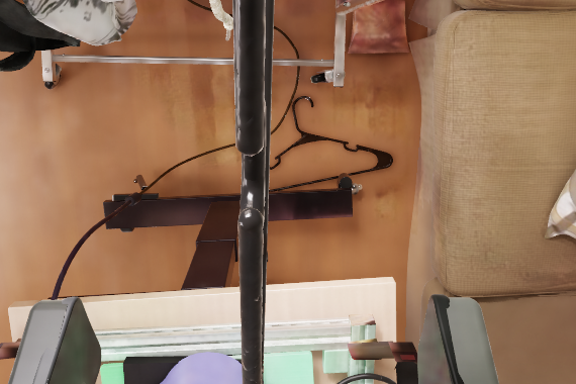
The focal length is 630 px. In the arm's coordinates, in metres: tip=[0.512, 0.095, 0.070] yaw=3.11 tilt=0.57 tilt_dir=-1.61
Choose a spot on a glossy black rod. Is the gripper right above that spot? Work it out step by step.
Glossy black rod: pixel (255, 158)
Where the gripper would land: (268, 163)
Error right in the picture ~ -0.002 m
Error up in the picture ~ 0.015 m
Picture right, in the arm's axes = (cos(yaw), sin(yaw)) = (cos(3.11), sin(3.11)) = (-1.000, 0.032)
Picture up, in the arm's axes = (-sin(yaw), cos(yaw)) = (-0.032, -1.000)
Move = error right * picture right + error up * picture up = -0.002 * (-1.000, 0.032) + 0.015 * (-0.032, -1.000) = (0.002, -0.015) m
Target = tip + move = (0.512, 0.095) + (0.002, -0.015) = (0.514, 0.080) m
Distance to move = sqrt(0.002**2 + (-0.015)**2) = 0.015 m
Lined up (within 0.02 m)? 0.015 < 0.02, so yes
